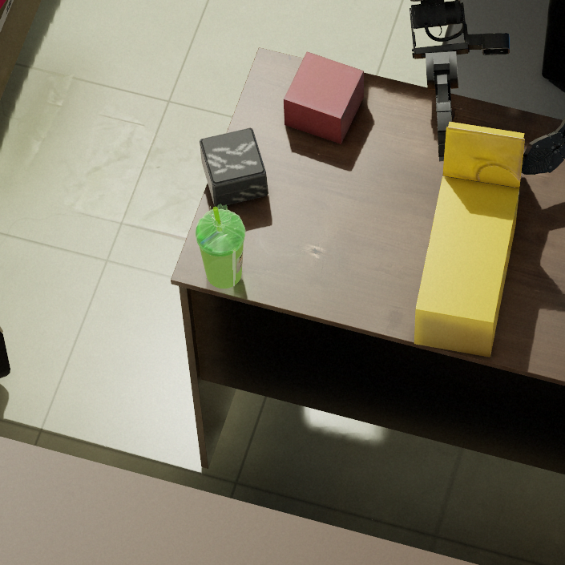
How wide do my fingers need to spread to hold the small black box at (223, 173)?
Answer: approximately 0.11 m
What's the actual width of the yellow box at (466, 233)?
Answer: approximately 0.14 m
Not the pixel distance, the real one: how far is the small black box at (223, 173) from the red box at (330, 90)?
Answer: approximately 0.25 m
